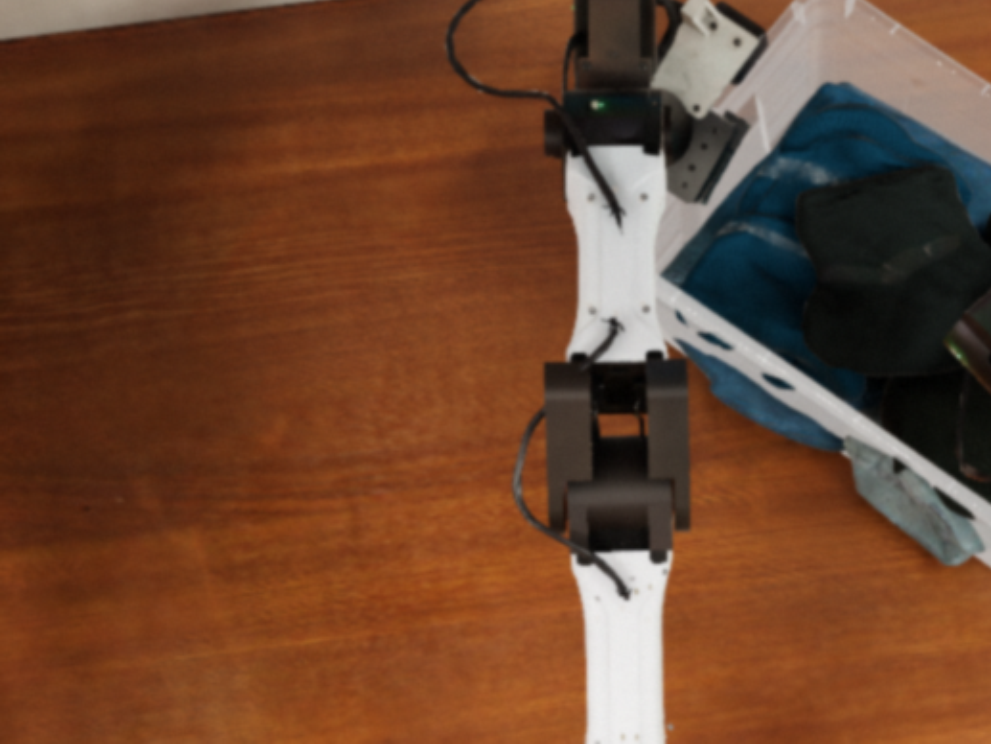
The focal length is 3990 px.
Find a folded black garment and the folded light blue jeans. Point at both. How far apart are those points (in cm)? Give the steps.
Folded black garment: pixel (892, 269), depth ≈ 280.5 cm
Folded light blue jeans: pixel (936, 522), depth ≈ 281.8 cm
Gap across the image ≈ 18.2 cm
Depth gap = 281.8 - 280.5 = 1.3 cm
Total distance = sqrt(gap across the image^2 + depth gap^2) = sqrt(18.2^2 + 1.3^2) = 18.2 cm
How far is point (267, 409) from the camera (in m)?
2.921
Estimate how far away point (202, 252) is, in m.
2.974
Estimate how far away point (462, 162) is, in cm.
300.2
